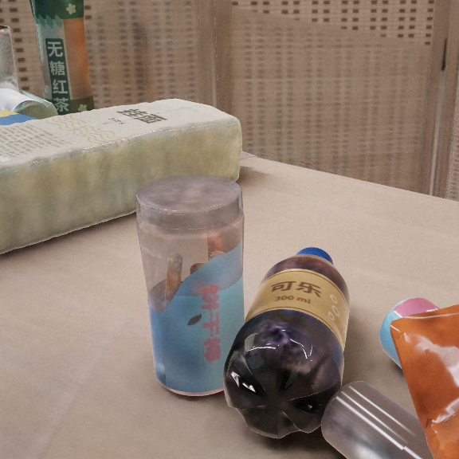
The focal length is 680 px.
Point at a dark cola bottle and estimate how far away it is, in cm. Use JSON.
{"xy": [276, 382], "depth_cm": 32.3}
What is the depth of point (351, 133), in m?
1.499
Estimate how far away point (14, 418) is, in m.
0.360
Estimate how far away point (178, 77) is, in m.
1.353
